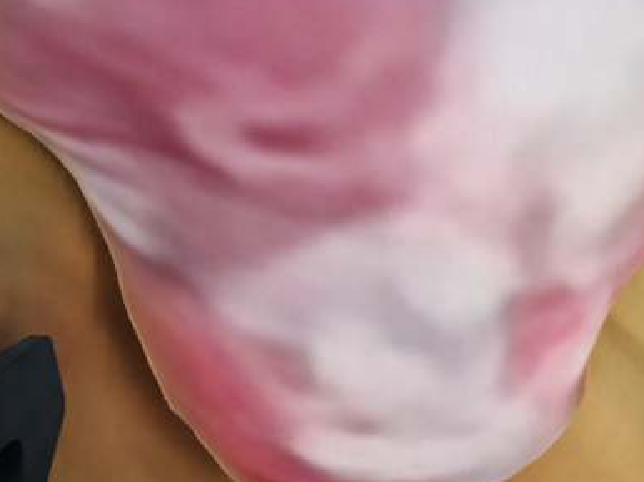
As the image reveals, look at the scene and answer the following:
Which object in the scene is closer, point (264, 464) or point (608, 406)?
point (264, 464)

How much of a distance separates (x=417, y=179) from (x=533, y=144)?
0.043 ft

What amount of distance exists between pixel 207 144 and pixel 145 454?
7.7 centimetres

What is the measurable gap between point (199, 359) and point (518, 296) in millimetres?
42

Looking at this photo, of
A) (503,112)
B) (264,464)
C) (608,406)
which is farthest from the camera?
(608,406)

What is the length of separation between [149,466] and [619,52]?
10.8 cm

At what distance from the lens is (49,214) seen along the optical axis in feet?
0.418

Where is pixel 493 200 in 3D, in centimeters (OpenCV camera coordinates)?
(1.9, -0.4, 8.8)

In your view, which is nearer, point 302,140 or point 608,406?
point 302,140

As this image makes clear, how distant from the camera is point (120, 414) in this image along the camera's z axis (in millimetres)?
143

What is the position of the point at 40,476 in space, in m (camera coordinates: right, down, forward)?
(-0.039, 0.032, 0.111)

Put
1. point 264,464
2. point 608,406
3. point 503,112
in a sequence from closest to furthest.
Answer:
point 503,112 < point 264,464 < point 608,406

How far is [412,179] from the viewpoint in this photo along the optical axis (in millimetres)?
86

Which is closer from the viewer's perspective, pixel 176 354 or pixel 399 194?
pixel 399 194

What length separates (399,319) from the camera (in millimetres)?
93

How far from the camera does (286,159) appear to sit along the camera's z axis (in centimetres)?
8.7

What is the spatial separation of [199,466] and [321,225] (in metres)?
0.074

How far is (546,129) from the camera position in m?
0.086

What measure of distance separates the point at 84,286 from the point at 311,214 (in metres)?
0.057

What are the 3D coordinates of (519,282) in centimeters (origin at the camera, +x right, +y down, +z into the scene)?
(2.3, 0.5, 9.3)

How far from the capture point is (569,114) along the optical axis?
0.086 m

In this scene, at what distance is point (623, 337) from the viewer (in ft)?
0.440

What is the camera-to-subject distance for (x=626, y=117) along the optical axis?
0.088 meters
